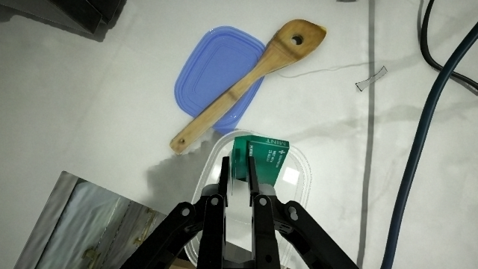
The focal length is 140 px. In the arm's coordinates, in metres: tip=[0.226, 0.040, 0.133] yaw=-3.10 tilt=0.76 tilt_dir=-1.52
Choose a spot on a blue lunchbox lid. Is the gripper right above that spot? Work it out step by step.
Blue lunchbox lid: at (202, 84)
Where the gripper would land: (239, 159)
Offset right in the picture ≈ -0.057 m
Offset up in the picture ≈ 0.114 m
Picture right, in the arm's axes = (cos(yaw), sin(yaw)) = (cos(-3.10), sin(-3.10)) = (-0.999, -0.042)
Picture up, in the arm's axes = (-sin(yaw), cos(yaw)) = (0.042, -0.999)
Move = offset right · picture right + offset up · picture up = -0.057 · (-0.999, -0.042) + 0.114 · (0.042, -0.999) = (0.062, -0.111) m
New position = tip + move = (0.226, 0.040) + (0.062, -0.111) = (0.288, -0.071) m
Length of the move = √(0.062² + (-0.111)²) = 0.127 m
Lined up (within 0.02 m)? 0.127 ≥ 0.02, so no
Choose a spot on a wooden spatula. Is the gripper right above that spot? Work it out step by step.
Wooden spatula: at (275, 55)
Where the gripper would land: (239, 159)
Offset right in the picture ≈ 0.058 m
Offset up in the picture ≈ 0.156 m
Picture right, in the arm's axes = (cos(yaw), sin(yaw)) = (cos(-3.10), sin(-3.10)) = (-0.999, -0.042)
Picture up, in the arm's axes = (-sin(yaw), cos(yaw)) = (0.042, -0.999)
Move = offset right · picture right + offset up · picture up = 0.058 · (-0.999, -0.042) + 0.156 · (0.042, -0.999) = (-0.051, -0.158) m
New position = tip + move = (0.226, 0.040) + (-0.051, -0.158) = (0.175, -0.118) m
Length of the move = √((-0.051)² + (-0.158)²) = 0.166 m
Lined up (within 0.02 m)? 0.166 ≥ 0.02, so no
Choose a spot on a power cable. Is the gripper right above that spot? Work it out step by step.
Power cable: at (412, 164)
Where the gripper would land: (239, 159)
Offset right in the picture ≈ 0.209 m
Offset up in the picture ≈ -0.007 m
Picture right, in the arm's axes = (cos(yaw), sin(yaw)) = (cos(-3.10), sin(-3.10)) = (-0.999, -0.042)
Picture up, in the arm's axes = (-sin(yaw), cos(yaw)) = (0.042, -0.999)
Move = offset right · picture right + offset up · picture up = 0.209 · (-0.999, -0.042) + (-0.007) · (0.042, -0.999) = (-0.209, -0.002) m
New position = tip + move = (0.226, 0.040) + (-0.209, -0.002) = (0.017, 0.038) m
Length of the move = √((-0.209)² + (-0.002)²) = 0.209 m
Lined up (within 0.02 m)? 0.209 ≥ 0.02, so no
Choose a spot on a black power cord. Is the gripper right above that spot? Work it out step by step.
Black power cord: at (427, 57)
Where the gripper would land: (239, 159)
Offset right in the picture ≈ 0.305 m
Offset up in the picture ≈ 0.158 m
Picture right, in the arm's axes = (cos(yaw), sin(yaw)) = (cos(-3.10), sin(-3.10)) = (-0.999, -0.042)
Picture up, in the arm's axes = (-sin(yaw), cos(yaw)) = (0.042, -0.999)
Move = offset right · picture right + offset up · picture up = 0.305 · (-0.999, -0.042) + 0.158 · (0.042, -0.999) = (-0.298, -0.171) m
New position = tip + move = (0.226, 0.040) + (-0.298, -0.171) = (-0.072, -0.131) m
Length of the move = √((-0.298)² + (-0.171)²) = 0.344 m
Lined up (within 0.02 m)? 0.344 ≥ 0.02, so no
